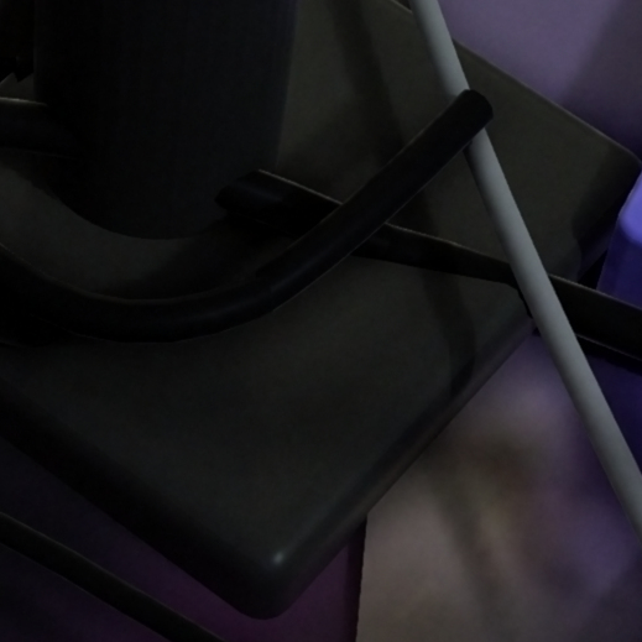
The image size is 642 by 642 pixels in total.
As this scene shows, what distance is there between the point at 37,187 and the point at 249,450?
0.148 feet

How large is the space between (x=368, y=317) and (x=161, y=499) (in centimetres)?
3.5

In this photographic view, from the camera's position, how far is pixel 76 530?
334 millimetres

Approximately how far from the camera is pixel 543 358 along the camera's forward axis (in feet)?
1.151

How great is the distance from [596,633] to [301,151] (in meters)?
0.071

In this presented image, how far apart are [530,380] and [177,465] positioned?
0.049 metres

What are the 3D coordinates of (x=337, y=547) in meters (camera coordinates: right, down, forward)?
(0.002, 0.027, 0.333)

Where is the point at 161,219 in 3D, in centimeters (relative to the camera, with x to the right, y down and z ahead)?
(-1.9, -1.2, 34.0)

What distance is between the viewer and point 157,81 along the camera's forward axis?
318 millimetres

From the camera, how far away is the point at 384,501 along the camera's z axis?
1.106ft

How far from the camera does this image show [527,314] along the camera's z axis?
0.346 meters

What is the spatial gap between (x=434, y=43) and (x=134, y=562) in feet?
0.243

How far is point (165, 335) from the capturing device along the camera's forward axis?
32.0 centimetres

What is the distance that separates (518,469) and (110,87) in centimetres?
6.8

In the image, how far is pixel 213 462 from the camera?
0.327 m

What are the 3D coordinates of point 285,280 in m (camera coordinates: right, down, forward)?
(-0.004, -0.005, 0.324)

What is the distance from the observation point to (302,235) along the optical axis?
1.127 feet

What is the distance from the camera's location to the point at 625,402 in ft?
1.143
